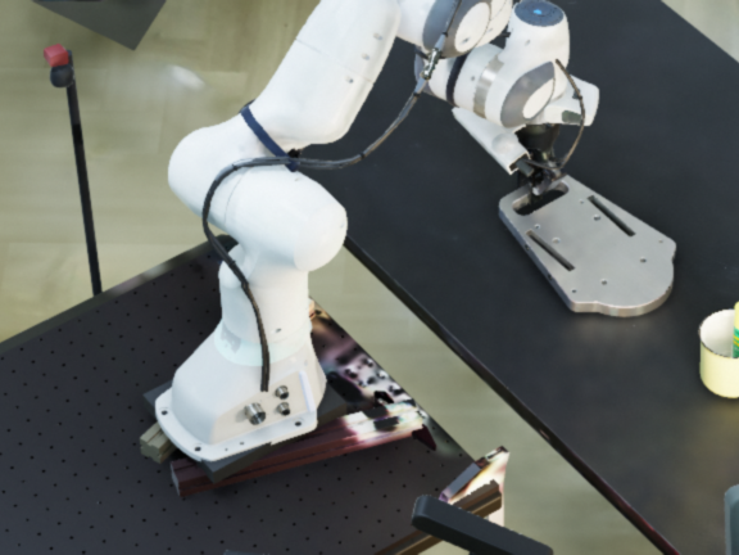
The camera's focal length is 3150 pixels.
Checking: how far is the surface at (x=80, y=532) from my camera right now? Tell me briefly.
The surface at (x=80, y=532) sits 399 cm from the camera.
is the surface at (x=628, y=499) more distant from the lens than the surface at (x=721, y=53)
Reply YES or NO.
NO
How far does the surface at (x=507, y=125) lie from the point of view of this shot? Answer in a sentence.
The range from the camera to the surface at (x=507, y=125) is 426 cm.
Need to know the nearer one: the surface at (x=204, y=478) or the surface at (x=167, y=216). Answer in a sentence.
When the surface at (x=204, y=478) and the surface at (x=167, y=216) are compared by distance to the camera, the closer is the surface at (x=204, y=478).
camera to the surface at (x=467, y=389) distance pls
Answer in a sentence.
The distance between the camera and the surface at (x=467, y=389) comes out to 531 cm.
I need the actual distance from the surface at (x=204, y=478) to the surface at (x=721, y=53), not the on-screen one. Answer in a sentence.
Between the surface at (x=204, y=478) and the surface at (x=721, y=53), the distance is 123 cm.
